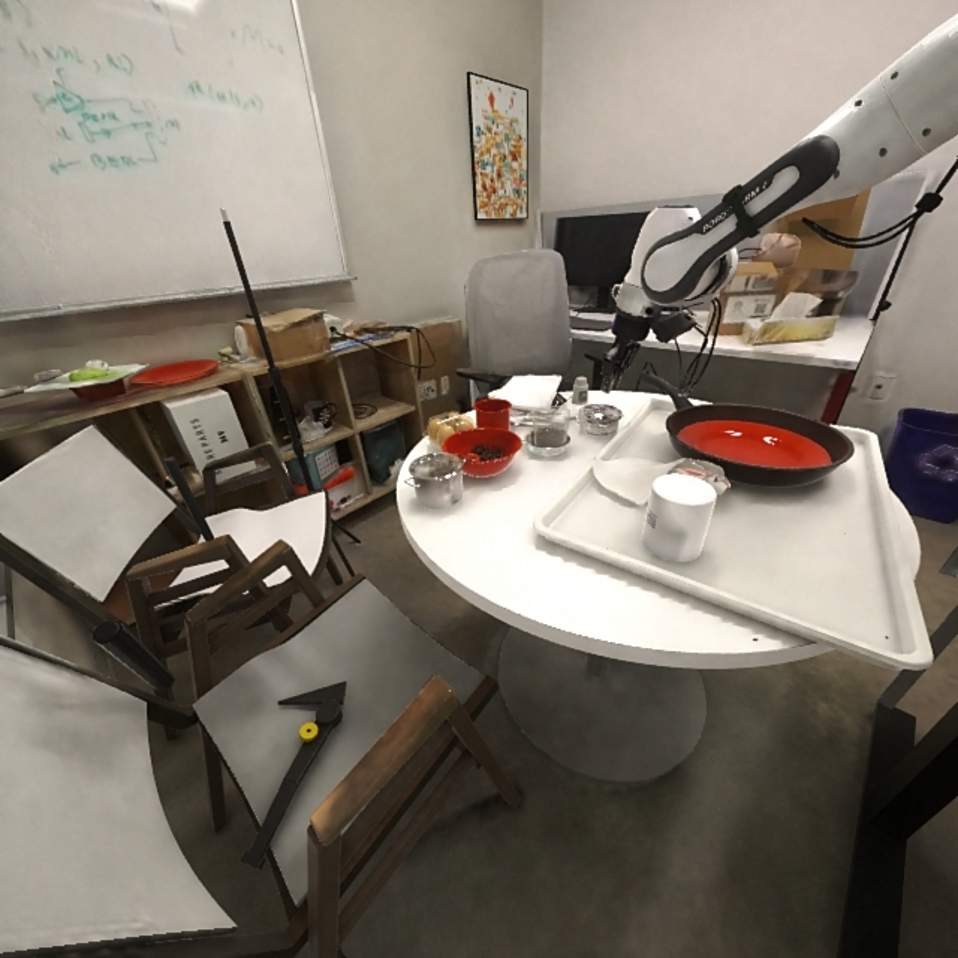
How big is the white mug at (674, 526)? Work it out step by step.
Actual size ≈ 12.3 cm
Edges: (667, 559), (687, 476)
Apparent size = sqrt((687 - 667)^2 + (559 - 476)^2) = 85 px
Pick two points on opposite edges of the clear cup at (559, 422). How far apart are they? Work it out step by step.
Actual size ≈ 12.0 cm
Edges: (533, 430), (586, 416)
Apparent size = sqrt((586 - 533)^2 + (430 - 416)^2) = 55 px
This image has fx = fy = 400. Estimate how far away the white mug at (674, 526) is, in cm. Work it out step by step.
Depth = focal length * actual size / apparent size = 400 * 12.3 / 85 = 57.9 cm
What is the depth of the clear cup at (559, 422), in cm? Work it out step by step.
Depth = focal length * actual size / apparent size = 400 * 12.0 / 55 = 87.3 cm
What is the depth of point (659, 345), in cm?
166.6
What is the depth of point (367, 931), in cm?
77.1
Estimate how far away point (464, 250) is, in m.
2.268
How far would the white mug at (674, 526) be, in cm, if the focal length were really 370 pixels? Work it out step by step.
Depth = focal length * actual size / apparent size = 370 * 12.3 / 85 = 53.5 cm
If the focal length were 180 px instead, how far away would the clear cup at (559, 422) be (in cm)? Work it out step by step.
Depth = focal length * actual size / apparent size = 180 * 12.0 / 55 = 39.3 cm
